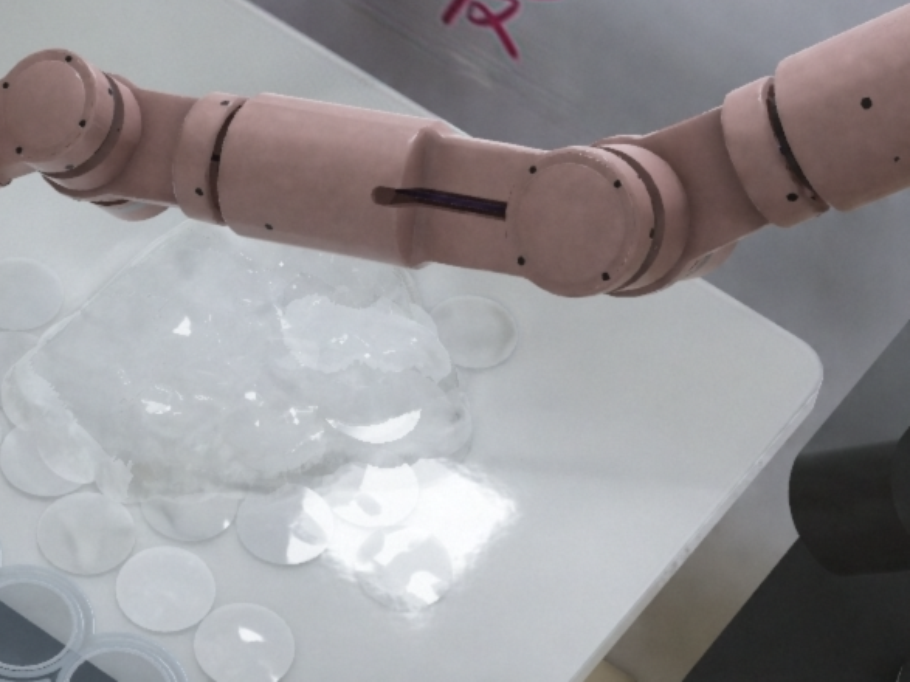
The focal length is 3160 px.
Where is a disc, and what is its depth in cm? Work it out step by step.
Position in the image: (227, 657)
Edges: (193, 642), (294, 642)
Apparent size = 294 - 193 = 101 px
Real size: about 5.3 cm
Distance from the camera = focal length * real size / apparent size = 3160 * 5.3 / 101 = 165.8 cm
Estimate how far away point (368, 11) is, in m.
2.151
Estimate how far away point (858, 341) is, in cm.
206.0
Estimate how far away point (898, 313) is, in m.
2.017
